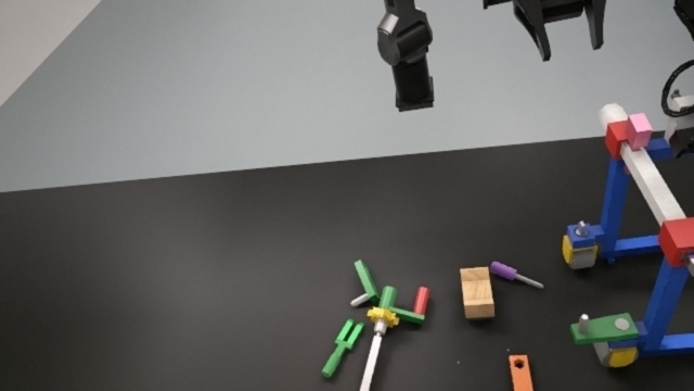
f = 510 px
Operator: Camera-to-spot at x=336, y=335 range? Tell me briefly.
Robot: 69.1 centimetres.
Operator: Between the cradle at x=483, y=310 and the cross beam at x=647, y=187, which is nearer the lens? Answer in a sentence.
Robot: I'd say the cross beam.
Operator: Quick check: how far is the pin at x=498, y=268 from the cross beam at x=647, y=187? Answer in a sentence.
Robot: I'd say 24.7 centimetres.
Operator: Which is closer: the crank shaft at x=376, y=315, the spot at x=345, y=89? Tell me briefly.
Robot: The crank shaft at x=376, y=315, I think.
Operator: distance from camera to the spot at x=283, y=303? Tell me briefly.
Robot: Somewhere near 74.9 centimetres.
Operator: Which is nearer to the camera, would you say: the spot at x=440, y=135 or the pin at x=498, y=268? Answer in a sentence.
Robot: The pin at x=498, y=268 is in front.
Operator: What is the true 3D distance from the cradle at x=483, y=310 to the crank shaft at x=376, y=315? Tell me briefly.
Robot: Around 13.4 centimetres.
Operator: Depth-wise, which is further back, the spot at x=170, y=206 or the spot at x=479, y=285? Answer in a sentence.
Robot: The spot at x=170, y=206 is deeper.
